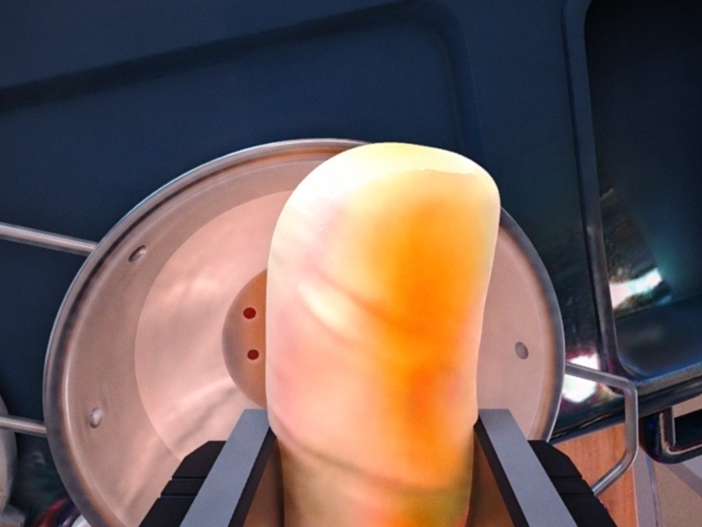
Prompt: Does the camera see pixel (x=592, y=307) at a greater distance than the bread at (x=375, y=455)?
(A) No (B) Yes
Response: B

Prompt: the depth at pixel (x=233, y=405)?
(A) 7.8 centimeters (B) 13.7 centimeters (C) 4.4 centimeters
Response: B

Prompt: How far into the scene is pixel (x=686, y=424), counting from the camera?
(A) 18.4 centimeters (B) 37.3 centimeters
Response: A

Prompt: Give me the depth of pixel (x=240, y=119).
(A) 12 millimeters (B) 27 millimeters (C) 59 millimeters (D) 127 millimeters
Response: D

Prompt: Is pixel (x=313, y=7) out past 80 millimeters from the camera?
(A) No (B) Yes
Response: B

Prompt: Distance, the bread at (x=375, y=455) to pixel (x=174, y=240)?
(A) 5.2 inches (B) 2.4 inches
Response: B

